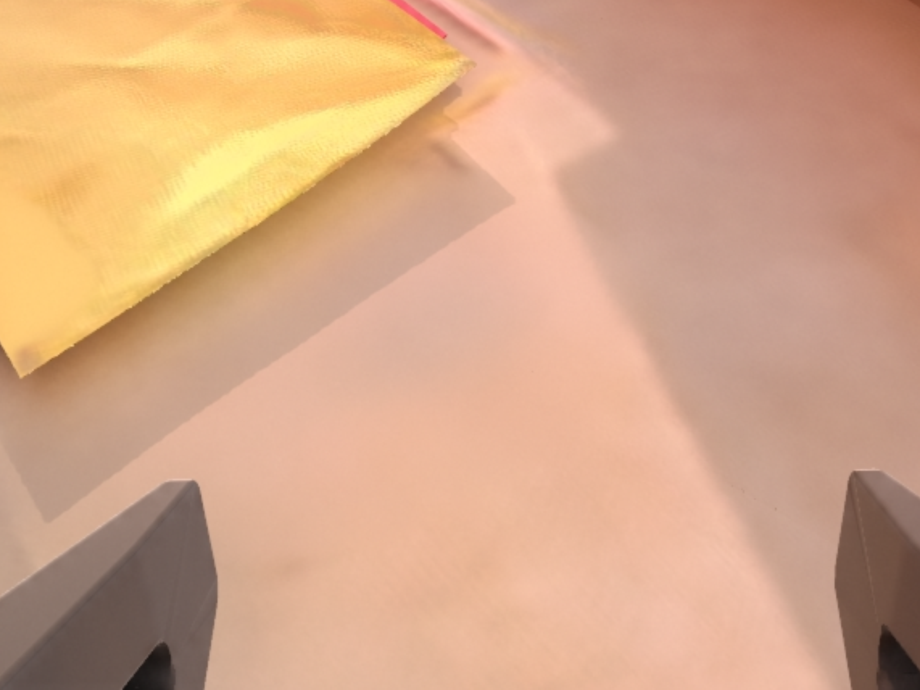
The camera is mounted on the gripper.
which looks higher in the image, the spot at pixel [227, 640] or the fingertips In the image, the fingertips appear higher than the spot at pixel [227, 640].
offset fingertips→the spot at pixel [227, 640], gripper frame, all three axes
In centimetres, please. Shift 6.1 centimeters left, 11.0 centimeters down and 9.0 centimeters forward.
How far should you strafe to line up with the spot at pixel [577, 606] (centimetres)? For the spot at pixel [577, 606]: 1.0 centimeters right.
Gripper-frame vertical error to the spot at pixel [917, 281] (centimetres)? The up/down move of the end effector in its own frame that lines it up with the spot at pixel [917, 281] is 9.9 centimeters down.
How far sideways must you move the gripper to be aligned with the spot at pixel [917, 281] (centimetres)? For the spot at pixel [917, 281]: 10.9 centimeters right.
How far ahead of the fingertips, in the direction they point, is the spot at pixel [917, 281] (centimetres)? Looks like 21.2 centimeters.
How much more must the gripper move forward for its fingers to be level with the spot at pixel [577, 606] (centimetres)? Around 10.4 centimeters to go.
